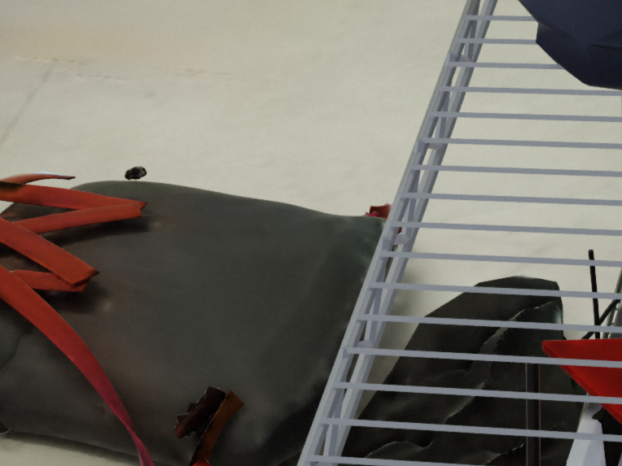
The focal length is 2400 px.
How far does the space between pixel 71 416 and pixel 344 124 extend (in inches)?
22.02

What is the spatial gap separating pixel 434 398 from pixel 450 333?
8.4cm

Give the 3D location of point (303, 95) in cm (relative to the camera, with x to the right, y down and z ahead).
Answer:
(-0.8, -14.1, 245.0)

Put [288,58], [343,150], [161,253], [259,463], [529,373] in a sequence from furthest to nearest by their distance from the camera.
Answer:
[288,58]
[343,150]
[161,253]
[259,463]
[529,373]

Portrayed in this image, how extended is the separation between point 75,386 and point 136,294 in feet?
0.31

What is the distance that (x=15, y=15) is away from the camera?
104.55 inches

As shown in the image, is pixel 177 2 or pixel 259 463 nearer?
pixel 259 463

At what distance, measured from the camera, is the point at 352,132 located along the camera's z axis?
93.67 inches

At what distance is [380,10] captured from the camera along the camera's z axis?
2589 mm

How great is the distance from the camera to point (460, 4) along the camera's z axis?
2.59 metres

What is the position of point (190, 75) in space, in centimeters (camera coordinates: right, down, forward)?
(-12.7, -16.5, 250.6)

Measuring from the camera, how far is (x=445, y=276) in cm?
215.4

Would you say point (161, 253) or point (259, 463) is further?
point (161, 253)

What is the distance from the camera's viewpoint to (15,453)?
199.1cm

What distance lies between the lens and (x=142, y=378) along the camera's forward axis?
6.329 ft

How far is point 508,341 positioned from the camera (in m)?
1.99

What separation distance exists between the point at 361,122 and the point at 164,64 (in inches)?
10.04
